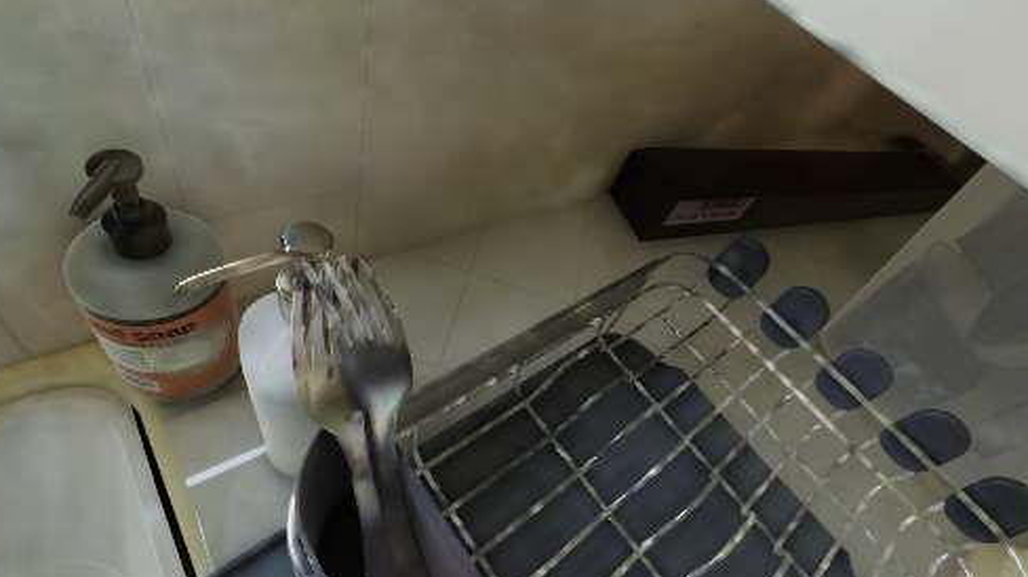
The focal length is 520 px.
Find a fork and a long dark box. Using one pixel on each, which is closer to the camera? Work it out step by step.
Fork: pixel (382, 394), depth ≈ 21.8 cm
Long dark box: pixel (702, 192), depth ≈ 59.9 cm
Compare the depths: 21.8 < 59.9
Answer: fork
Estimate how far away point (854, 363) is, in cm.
39.2
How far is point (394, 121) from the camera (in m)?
0.368
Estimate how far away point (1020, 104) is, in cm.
12.4
